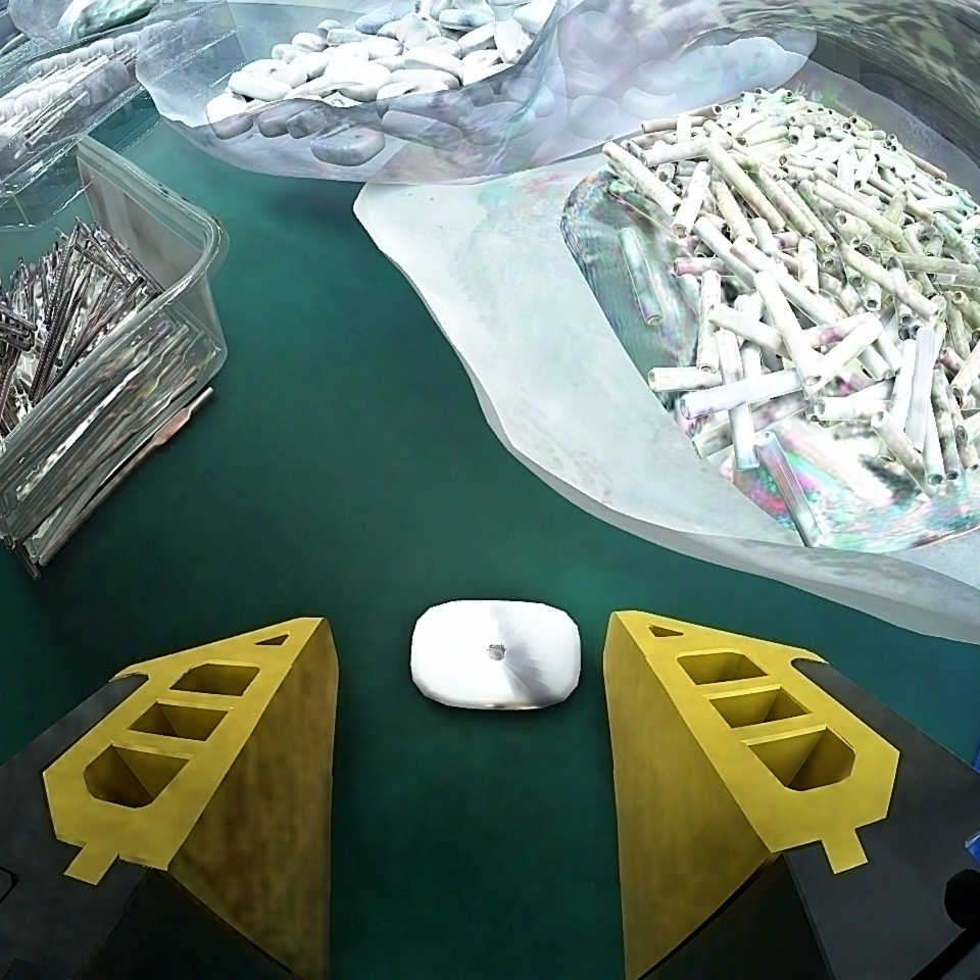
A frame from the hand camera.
<question>Width across the white rounded block seen at <470, 655>, please.</question>
<answer>22 millimetres.</answer>
<question>Please report the distance between the lens and the white rounded block seen at <470, 655>.
A) 31 millimetres
B) 70 millimetres
C) 104 millimetres
D) 46 millimetres</question>
<answer>C</answer>
<question>Length of the white rounded block seen at <470, 655> (longest side)?
A) 34 millimetres
B) 17 millimetres</question>
<answer>A</answer>
